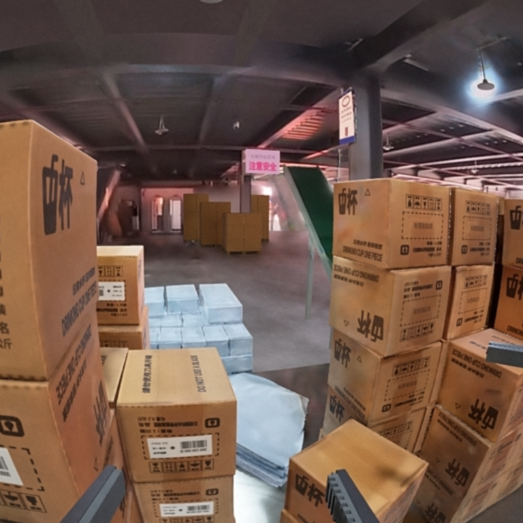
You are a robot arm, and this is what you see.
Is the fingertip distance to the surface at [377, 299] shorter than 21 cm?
No
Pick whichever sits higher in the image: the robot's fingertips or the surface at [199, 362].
The surface at [199, 362]
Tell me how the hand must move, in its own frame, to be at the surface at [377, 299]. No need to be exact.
20 cm to the right, 5 cm up and 33 cm forward
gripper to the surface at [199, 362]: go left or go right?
Left
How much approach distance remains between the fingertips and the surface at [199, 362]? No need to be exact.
32 cm
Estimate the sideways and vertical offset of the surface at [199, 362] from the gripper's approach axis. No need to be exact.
5 cm to the left and 3 cm down
